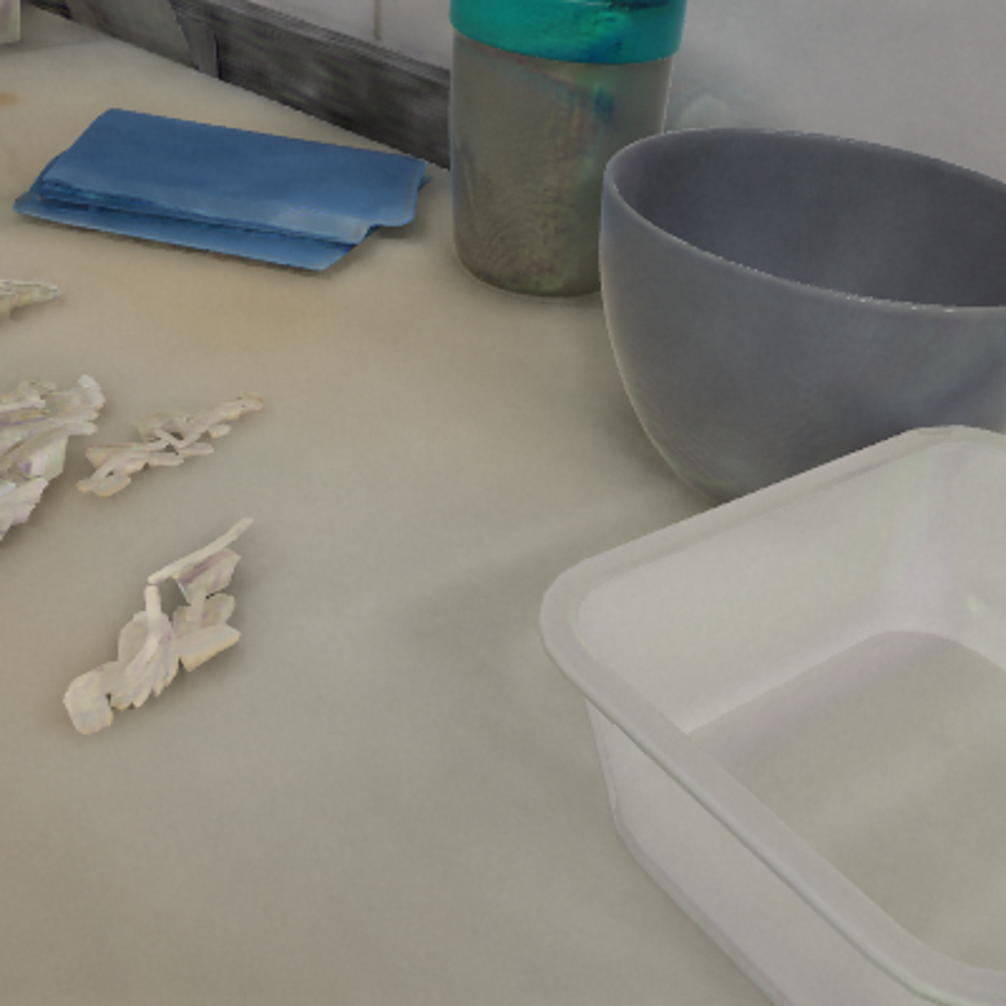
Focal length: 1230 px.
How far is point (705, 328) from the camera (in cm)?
31.6
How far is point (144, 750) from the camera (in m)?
0.27
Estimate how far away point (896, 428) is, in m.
0.32
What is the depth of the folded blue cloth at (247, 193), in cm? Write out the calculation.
True size ≈ 14.9 cm
Opposite edges: (48, 162), (411, 220)
Size in pixels = √((411 - 48)² + (220 - 162)²) = 368 px
Depth = focal length · true size / size in pixels = 1230 · 14.9 / 368 = 49.8 cm
